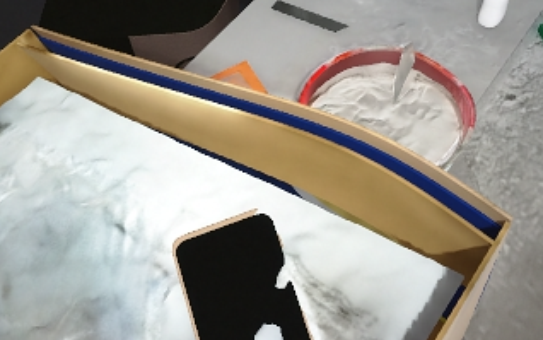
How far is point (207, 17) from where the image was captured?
1.53m

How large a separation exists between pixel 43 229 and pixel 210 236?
0.12 meters

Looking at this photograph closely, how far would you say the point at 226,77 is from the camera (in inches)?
26.15

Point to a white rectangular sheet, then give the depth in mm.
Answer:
[50,252], 427 mm

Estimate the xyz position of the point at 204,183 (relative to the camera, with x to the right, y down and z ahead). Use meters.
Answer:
(-0.050, 0.010, 0.451)

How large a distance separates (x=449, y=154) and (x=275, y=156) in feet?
0.70

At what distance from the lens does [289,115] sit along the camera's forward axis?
1.440ft

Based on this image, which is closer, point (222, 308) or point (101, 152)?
point (222, 308)

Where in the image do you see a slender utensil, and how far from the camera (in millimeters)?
(407, 52), 643 millimeters

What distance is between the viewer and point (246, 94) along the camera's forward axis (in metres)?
0.45

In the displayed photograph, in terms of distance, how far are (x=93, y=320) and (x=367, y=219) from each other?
0.691 ft

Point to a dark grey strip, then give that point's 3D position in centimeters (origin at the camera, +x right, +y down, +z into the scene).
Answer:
(291, 9), at (2.4, -19.9, 75.2)

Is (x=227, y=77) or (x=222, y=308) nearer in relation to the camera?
(x=222, y=308)

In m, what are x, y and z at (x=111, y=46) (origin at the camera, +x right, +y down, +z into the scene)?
(-0.408, -0.314, 1.540)

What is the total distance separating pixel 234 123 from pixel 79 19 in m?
1.25

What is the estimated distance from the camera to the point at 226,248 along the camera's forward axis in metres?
0.41

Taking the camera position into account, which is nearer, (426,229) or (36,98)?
(426,229)

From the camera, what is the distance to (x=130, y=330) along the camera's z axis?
1.292 ft

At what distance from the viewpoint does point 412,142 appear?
61.2 cm

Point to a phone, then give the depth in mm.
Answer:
(216,299), 394 mm

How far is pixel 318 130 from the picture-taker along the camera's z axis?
435mm
